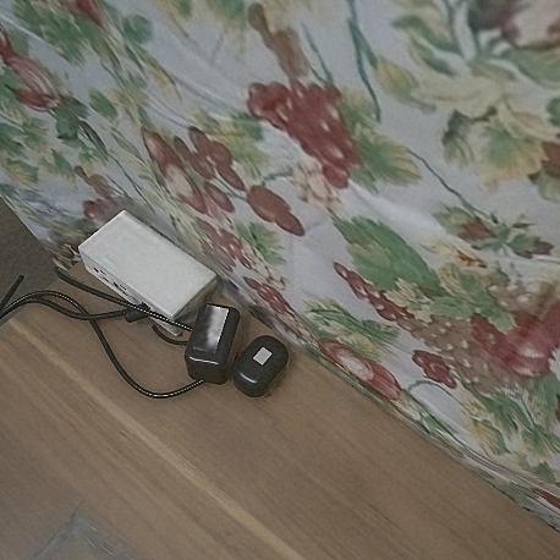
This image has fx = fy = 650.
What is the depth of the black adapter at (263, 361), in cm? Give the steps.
True span ≈ 6.5 cm
Edges: (238, 389), (281, 342)
Apparent span = √((281 − 238)² + (389 − 342)²) = 64 px
Depth = focal length × true span / apparent span = 650 × 6.5 / 64 = 66.0 cm
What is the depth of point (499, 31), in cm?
27.5
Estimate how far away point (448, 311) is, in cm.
47.9
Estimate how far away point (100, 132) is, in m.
0.644
